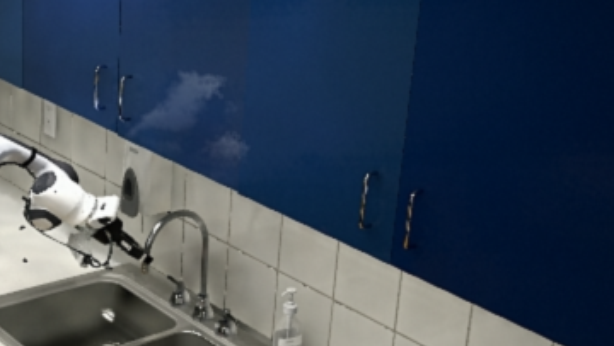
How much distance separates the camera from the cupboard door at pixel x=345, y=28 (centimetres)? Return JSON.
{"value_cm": 190}
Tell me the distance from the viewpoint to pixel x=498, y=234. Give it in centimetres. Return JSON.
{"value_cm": 173}
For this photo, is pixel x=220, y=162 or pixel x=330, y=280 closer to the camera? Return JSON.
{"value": "pixel x=220, y=162"}
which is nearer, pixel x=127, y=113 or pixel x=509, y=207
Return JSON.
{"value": "pixel x=509, y=207"}
